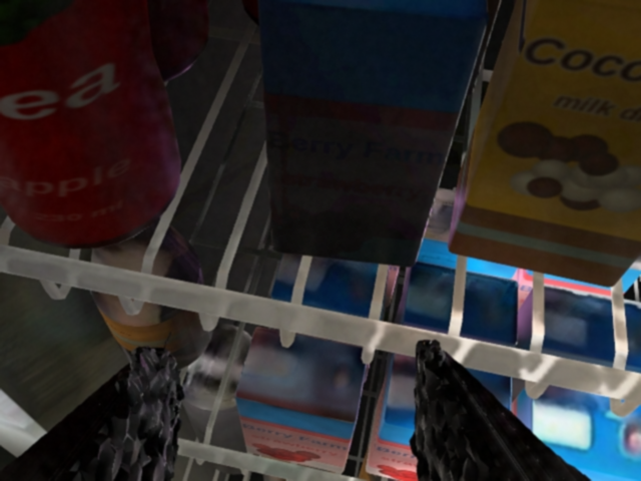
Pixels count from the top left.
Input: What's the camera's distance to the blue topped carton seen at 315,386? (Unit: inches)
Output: 9.0 in
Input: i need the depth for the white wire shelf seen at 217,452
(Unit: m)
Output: 0.275 m
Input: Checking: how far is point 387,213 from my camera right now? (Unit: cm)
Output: 14.8 cm
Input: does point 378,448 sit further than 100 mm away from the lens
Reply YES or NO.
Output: YES
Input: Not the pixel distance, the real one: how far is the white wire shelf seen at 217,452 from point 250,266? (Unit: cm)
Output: 33.1 cm
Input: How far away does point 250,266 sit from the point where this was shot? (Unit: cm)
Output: 59.9 cm
